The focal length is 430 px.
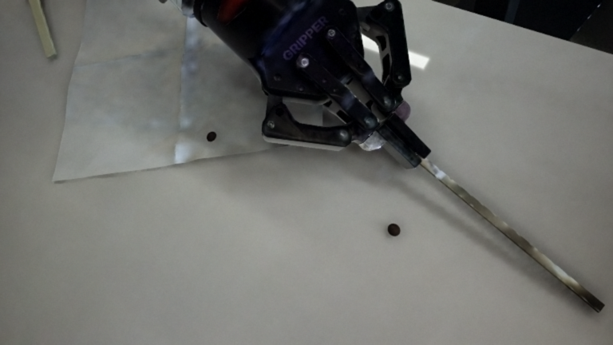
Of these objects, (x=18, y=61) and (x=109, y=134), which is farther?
(x=18, y=61)

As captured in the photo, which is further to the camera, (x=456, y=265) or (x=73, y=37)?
(x=73, y=37)

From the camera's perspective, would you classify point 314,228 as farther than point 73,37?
No

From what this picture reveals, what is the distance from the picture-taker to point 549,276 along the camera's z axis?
272 mm

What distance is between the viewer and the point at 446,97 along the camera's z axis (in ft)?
1.081

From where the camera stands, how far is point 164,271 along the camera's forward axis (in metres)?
0.335

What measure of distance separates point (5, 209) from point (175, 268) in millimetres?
187

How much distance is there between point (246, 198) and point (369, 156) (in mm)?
101

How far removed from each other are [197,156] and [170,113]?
5.5 centimetres

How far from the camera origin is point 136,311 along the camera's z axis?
0.329 m

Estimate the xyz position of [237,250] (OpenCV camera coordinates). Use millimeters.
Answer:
(-52, 59, 327)

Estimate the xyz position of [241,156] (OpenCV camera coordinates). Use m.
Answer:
(-0.053, -0.013, 0.354)

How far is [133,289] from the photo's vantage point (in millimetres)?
336

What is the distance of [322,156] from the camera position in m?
0.337

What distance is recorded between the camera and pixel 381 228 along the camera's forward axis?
307mm

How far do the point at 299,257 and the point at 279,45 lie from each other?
0.487ft

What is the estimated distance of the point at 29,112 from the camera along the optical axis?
428 mm
